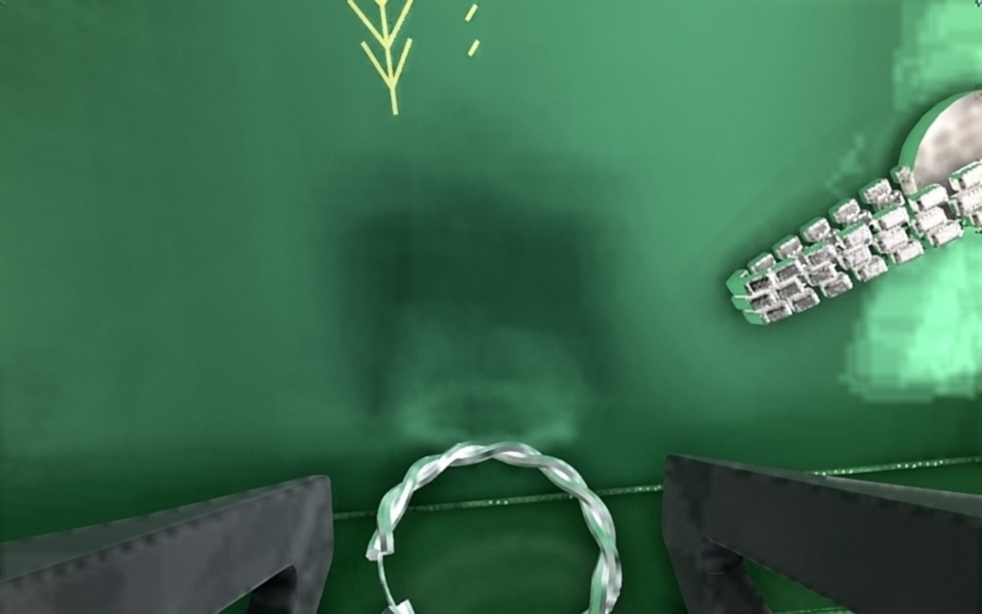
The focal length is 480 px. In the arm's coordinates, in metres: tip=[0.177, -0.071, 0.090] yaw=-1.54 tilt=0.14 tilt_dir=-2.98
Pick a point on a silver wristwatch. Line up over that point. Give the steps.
Silver wristwatch: pixel (925, 180)
Spot straight below the gripper: (495, 444)
Offset right in the picture ≈ 0.072 m
Offset up in the picture ≈ 0.051 m
Picture right, in the arm's axes = (cos(yaw), sin(yaw)) = (cos(-1.54), sin(-1.54)) = (0.031, -1.000)
Picture up, in the arm's axes = (-sin(yaw), cos(yaw)) = (1.000, 0.031)
Move = offset right × picture right + offset up × picture up = 0.072 × (0.031, -1.000) + 0.051 × (1.000, 0.031) = (0.053, -0.070) m
Target = tip + move = (0.177, -0.071) + (0.053, -0.070) = (0.230, -0.141) m
Distance to move = √(0.053² + (-0.070)²) = 0.088 m
Lined up before the move (within 0.02 m)? 0.088 ≥ 0.02, so no
